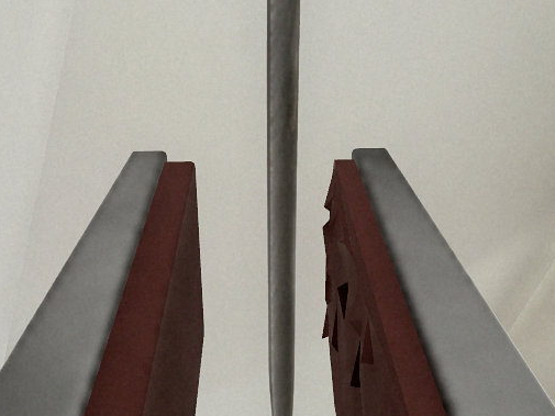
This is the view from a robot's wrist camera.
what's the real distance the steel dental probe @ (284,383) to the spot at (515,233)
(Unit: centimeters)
~4.2 centimeters
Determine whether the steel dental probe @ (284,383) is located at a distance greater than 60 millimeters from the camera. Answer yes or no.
yes
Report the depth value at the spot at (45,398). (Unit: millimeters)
~37 millimeters
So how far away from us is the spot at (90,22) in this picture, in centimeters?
~9.9 centimeters
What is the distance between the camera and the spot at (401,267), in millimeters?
~50 millimeters
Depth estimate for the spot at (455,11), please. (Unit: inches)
~3.5 inches
